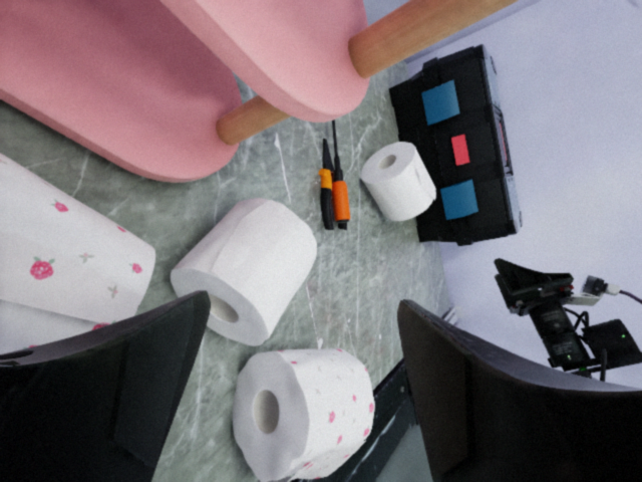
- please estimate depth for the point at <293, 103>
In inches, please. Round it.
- roughly 7in
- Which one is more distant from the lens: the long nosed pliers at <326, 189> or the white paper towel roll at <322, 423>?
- the long nosed pliers
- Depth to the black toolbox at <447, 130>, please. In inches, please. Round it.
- roughly 28in
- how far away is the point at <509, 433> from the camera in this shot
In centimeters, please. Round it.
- roughly 7cm
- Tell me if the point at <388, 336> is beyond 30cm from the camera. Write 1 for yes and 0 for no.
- 1
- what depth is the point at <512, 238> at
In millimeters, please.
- roughly 880mm
